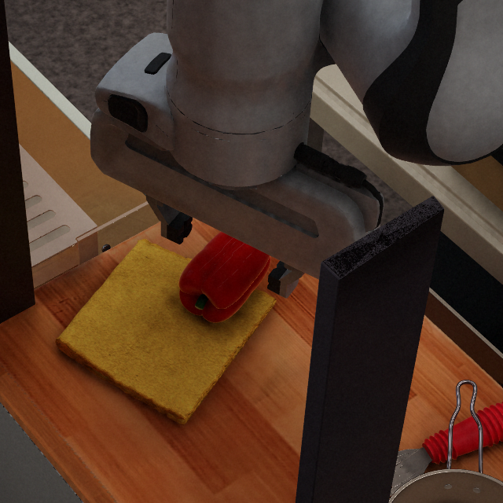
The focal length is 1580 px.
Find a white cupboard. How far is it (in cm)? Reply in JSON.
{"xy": [24, 62], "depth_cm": 136.8}
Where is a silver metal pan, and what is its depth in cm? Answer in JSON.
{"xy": [415, 490], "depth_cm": 97.9}
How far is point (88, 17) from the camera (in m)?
2.032
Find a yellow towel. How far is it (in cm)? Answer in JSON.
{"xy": [177, 354], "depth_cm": 105.8}
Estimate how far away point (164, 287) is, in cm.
109.5
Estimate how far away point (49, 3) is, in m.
2.047
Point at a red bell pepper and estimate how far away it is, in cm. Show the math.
Location: (200, 294)
Opposite edges: (194, 256), (247, 297)
Size in pixels = √((247 - 194)² + (297 - 256)²) = 67 px
Physical size ≈ 4.5 cm
Distance from the camera = focal length · physical size / size in pixels = 1580 · 4.5 / 67 = 106.1 cm
